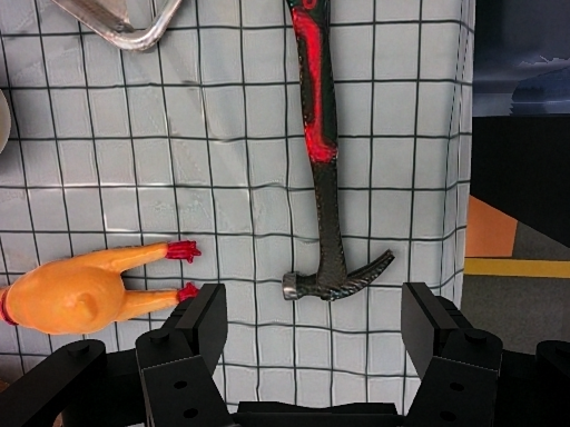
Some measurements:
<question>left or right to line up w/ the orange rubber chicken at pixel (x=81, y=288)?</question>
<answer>Left, that's it.</answer>
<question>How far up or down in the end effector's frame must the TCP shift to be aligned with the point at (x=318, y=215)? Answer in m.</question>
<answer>Move 0.016 m down.</answer>
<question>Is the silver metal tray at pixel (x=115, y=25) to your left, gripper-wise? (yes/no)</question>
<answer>Yes.</answer>
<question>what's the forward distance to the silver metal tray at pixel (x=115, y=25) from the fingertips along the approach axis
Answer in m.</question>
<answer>0.246 m along the approach axis.</answer>
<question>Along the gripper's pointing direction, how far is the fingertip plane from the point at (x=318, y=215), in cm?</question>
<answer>I'd say 23.3 cm.</answer>
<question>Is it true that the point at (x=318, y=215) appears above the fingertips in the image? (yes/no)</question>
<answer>Yes.</answer>
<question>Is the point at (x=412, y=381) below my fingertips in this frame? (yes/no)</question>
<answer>Yes.</answer>
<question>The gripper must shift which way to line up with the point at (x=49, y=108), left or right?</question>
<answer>Easy: left.</answer>
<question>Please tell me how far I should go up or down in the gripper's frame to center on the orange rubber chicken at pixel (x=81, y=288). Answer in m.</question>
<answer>The gripper should go 0.079 m down.</answer>
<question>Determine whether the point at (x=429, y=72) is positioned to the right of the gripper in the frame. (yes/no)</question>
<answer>Yes.</answer>
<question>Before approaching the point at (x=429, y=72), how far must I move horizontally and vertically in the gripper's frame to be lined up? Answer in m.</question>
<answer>The alignment correction needed for the point at (x=429, y=72) in gripper coordinates is 0.100 m right and 0.106 m up.</answer>
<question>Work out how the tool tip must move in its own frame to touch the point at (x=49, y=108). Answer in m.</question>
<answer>The gripper should go 0.246 m left, 0.078 m up and 0.261 m forward.</answer>
